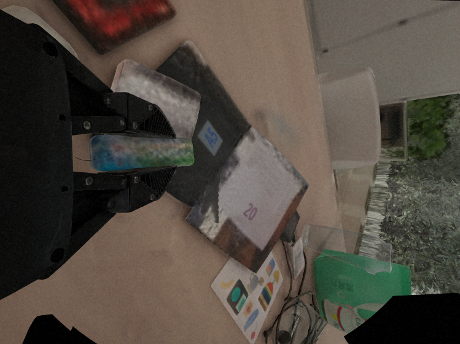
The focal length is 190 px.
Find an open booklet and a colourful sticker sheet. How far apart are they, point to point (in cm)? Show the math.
Open booklet: at (260, 179), depth ≈ 39.3 cm
Colourful sticker sheet: at (237, 289), depth ≈ 37.1 cm
Difference across the image ≈ 21.2 cm
Depth difference = 39.3 - 37.1 = 2.2 cm
Distance = sqrt(difference across the image^2 + depth difference^2) = sqrt(21.2^2 + 2.2^2) = 21.3 cm
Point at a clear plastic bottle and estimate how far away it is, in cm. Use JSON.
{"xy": [330, 245], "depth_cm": 53.1}
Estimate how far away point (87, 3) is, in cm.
18.9
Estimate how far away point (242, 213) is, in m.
0.363
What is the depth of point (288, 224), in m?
0.473
